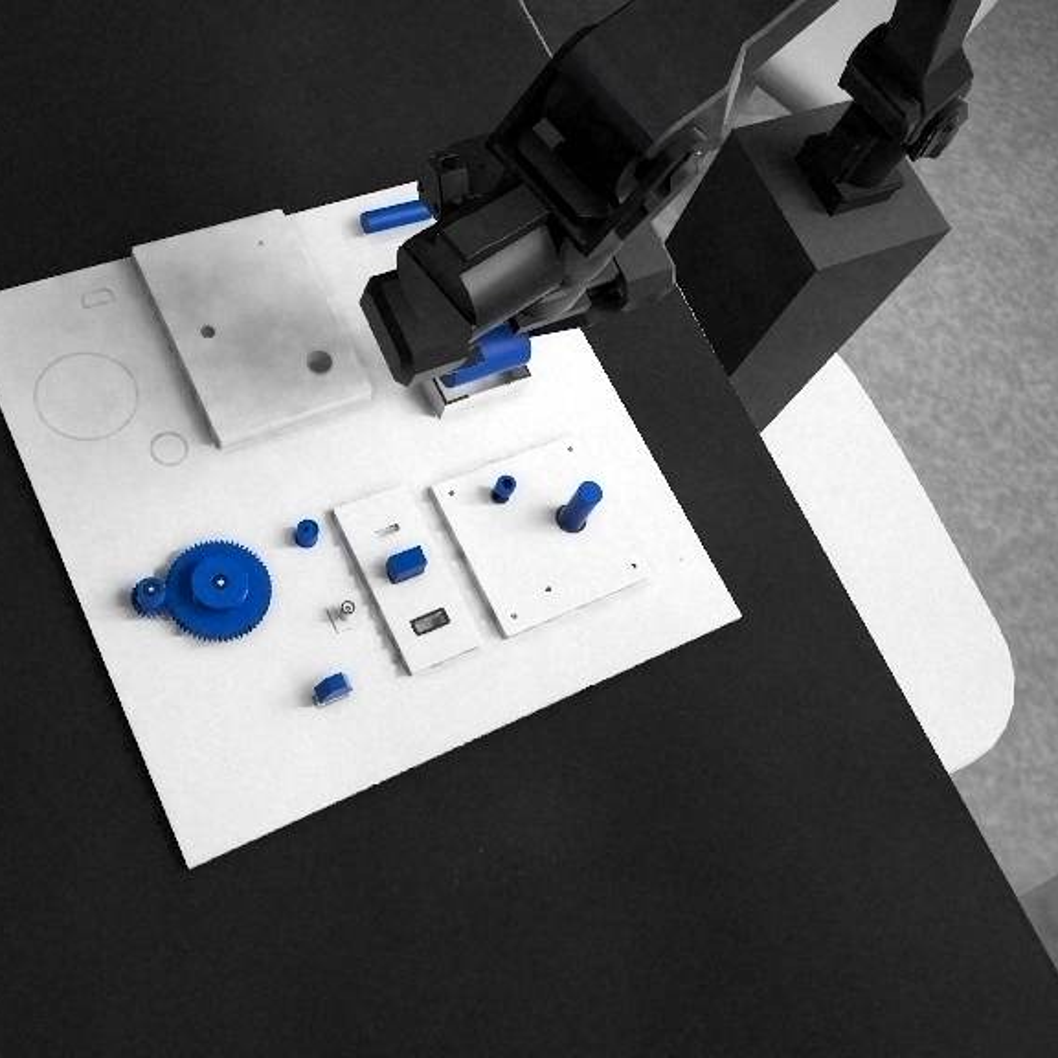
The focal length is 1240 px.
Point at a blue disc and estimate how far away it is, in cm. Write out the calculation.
Position in the image: (208, 603)
Opposite edges: (171, 591), (271, 591)
Size in pixels = 271 - 171 = 100 px
Real size ~ 5.8 cm
Distance = focal length * real size / size in pixels = 1240 * 5.8 / 100 = 71.9 cm
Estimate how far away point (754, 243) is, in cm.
102.4
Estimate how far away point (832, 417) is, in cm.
163.0
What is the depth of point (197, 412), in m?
0.789
